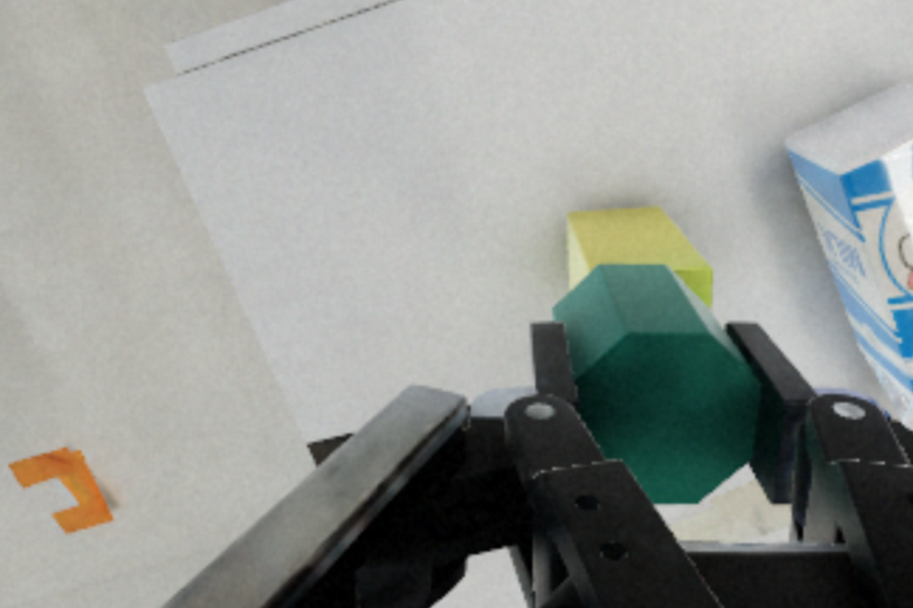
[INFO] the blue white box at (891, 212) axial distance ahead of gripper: 4.1 cm.
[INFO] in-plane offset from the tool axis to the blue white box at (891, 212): 7.1 cm to the right and 2.1 cm up.
